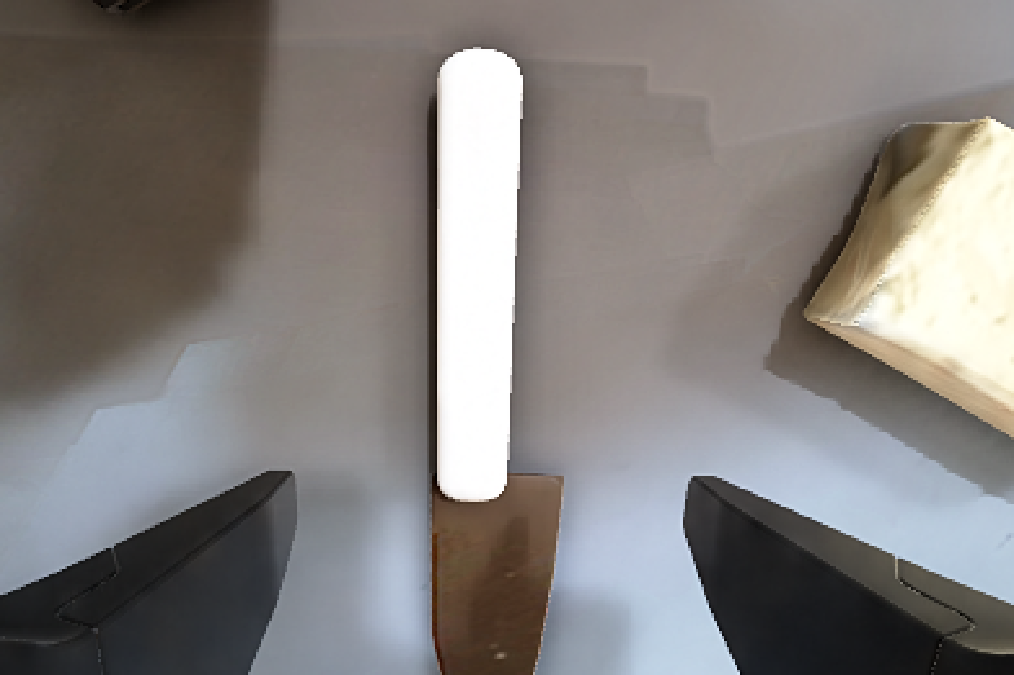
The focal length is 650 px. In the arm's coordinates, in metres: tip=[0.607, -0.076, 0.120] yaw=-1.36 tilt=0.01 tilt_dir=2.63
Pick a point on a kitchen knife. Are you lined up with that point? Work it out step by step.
Kitchen knife: at (516, 539)
Spot straight below the gripper: (481, 382)
Gap right in the picture ≈ 0.012 m
Gap up in the picture ≈ -0.054 m
Picture right, in the arm's axes = (cos(yaw), sin(yaw)) = (cos(-1.36), sin(-1.36)) = (0.209, -0.978)
Picture up, in the arm's axes = (-sin(yaw), cos(yaw)) = (0.978, 0.209)
Move = gap right × picture right + gap up × picture up = 0.012 × (0.209, -0.978) + (-0.054) × (0.978, 0.209) = (-0.050, -0.023) m
Target = tip + move = (0.607, -0.076) + (-0.050, -0.023) = (0.557, -0.099) m
Distance to move = √((-0.050)² + (-0.023)²) = 0.055 m
Lined up (within 0.02 m)? 0.055 ≥ 0.02, so no
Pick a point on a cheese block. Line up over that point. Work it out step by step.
Cheese block: at (1010, 342)
Spot straight below the gripper: (481, 382)
Gap right in the picture ≈ 0.120 m
Gap up in the picture ≈ 0.018 m
Picture right, in the arm's axes = (cos(yaw), sin(yaw)) = (cos(-1.36), sin(-1.36)) = (0.209, -0.978)
Picture up, in the arm's axes = (-sin(yaw), cos(yaw)) = (0.978, 0.209)
Move = gap right × picture right + gap up × picture up = 0.120 × (0.209, -0.978) + 0.018 × (0.978, 0.209) = (0.043, -0.114) m
Target = tip + move = (0.607, -0.076) + (0.043, -0.114) = (0.650, -0.190) m
Distance to move = √(0.043² + (-0.114)²) = 0.122 m
Lined up already (within 0.02 m)? 0.122 ≥ 0.02, so no
